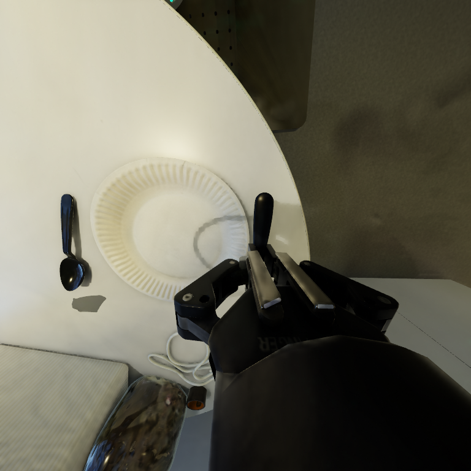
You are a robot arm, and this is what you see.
How far should the hand move laterally to line up with the dark tape roll in cm? -> 11.9 cm to the left
To aim at the black spoon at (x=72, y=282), where should the TCP go, across and up or down in cm? -> 30.3 cm to the left, 7.8 cm down
What is the forward (approach-axis) distance from the jaw tips to the black spoon in cm? -> 4.9 cm
Would you say the end effector should go up or down, in its camera view, to point directly at the dark tape roll? -> down
How far left or right should I steer the arm to line up with the white cable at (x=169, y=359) in cm? -> 17.4 cm to the left
Give the along-axis distance from the fingertip plane to the white cable. In cm, please. -> 5.4 cm
To line the tool tip up with the white cable, do you move up or down in the image? -> down
